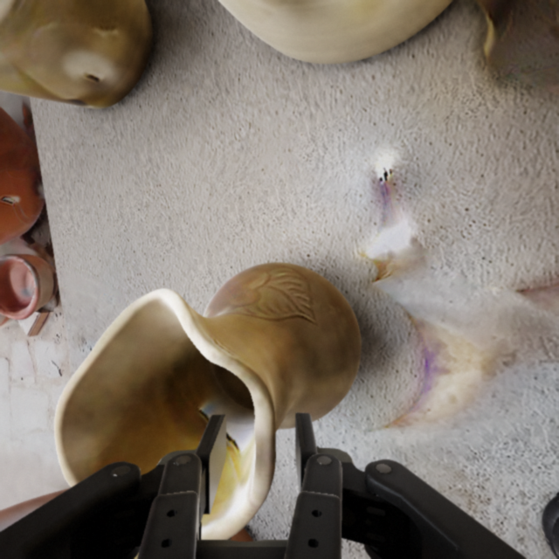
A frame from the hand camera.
How far ahead of the fingertips, along the gripper's axis, is pixel <538, 135>? Report lengths in cm.
16.2
For alignment with pixel <330, 72>, is a rightward move of the end effector required? Answer yes or no.
Yes
how far is pixel <460, 278> away from the gripper tips
Report lengths in cm.
27.9
After going 35 cm forward, am I still short of pixel <330, 72>? Answer yes or no.
No
